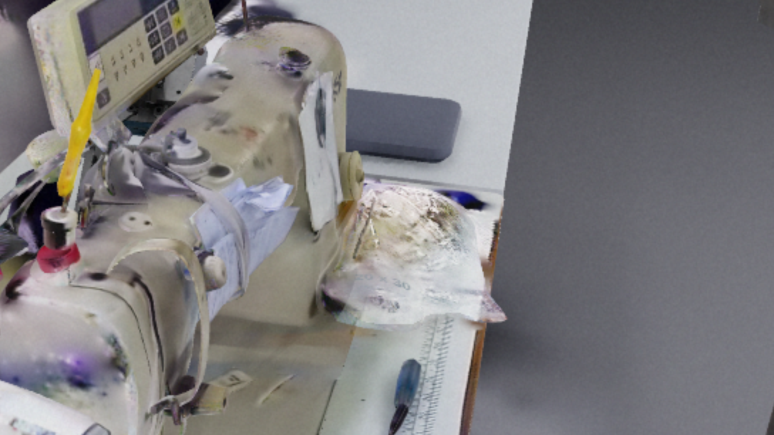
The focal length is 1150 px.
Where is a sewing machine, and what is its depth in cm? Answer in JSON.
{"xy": [101, 327], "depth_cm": 60.3}
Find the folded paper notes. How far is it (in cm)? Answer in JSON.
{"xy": [252, 203], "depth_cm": 73.8}
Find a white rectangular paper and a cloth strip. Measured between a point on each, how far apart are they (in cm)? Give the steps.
White rectangular paper: at (327, 189), depth: about 93.1 cm
Cloth strip: at (214, 196), depth: about 72.1 cm
Offset across the image: about 8.0 cm
Depth offset = 93.1 - 72.1 = 21.0 cm
Total distance = sqrt(offset across the image^2 + depth offset^2) = sqrt(8.0^2 + 21.0^2) = 22.5 cm
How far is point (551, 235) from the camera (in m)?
2.82
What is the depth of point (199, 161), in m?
0.74
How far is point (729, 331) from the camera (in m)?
2.45
